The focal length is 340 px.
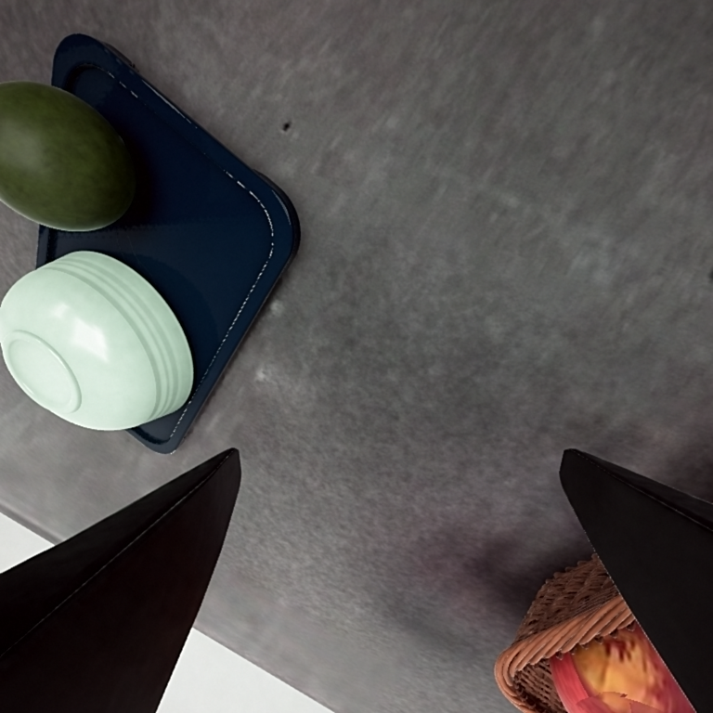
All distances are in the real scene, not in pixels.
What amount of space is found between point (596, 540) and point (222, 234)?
0.21m

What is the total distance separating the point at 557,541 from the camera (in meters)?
0.23

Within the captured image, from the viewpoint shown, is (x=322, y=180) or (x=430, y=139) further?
(x=322, y=180)

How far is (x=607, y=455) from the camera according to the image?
0.636 feet

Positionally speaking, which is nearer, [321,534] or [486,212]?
[486,212]

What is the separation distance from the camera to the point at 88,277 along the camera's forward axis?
0.694 ft

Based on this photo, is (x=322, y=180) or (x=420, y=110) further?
(x=322, y=180)

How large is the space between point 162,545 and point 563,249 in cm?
18.3

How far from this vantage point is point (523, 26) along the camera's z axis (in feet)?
0.43

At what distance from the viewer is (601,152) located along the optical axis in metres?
0.14

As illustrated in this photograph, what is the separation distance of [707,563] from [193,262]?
24.5cm

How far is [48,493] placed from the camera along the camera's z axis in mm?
453

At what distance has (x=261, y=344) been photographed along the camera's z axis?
0.24 m

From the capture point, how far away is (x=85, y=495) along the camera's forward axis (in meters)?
0.42

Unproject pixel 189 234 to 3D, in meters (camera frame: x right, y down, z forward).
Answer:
(-0.103, -0.075, 0.206)

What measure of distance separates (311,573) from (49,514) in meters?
0.42

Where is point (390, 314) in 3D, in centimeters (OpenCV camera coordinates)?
(2.0, -2.5, 19.7)

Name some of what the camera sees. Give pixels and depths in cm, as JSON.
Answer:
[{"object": "green fruit", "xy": [51, 187], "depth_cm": 15.5}, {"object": "pale green bowl", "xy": [125, 367], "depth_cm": 21.2}]
